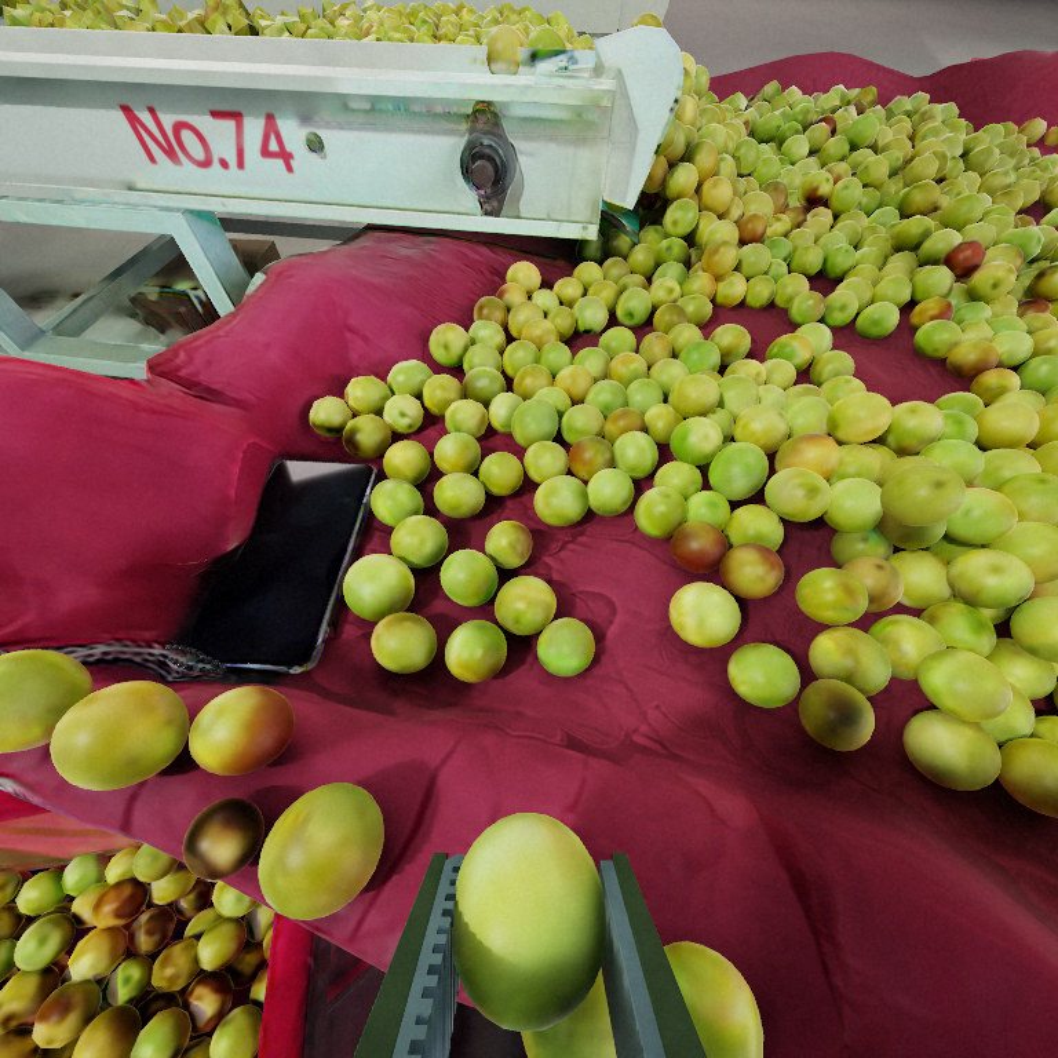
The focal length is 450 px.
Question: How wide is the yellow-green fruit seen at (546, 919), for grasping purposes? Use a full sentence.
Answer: The real-world width of the yellow-green fruit seen at (546, 919) is close to 3.1 centimetres.

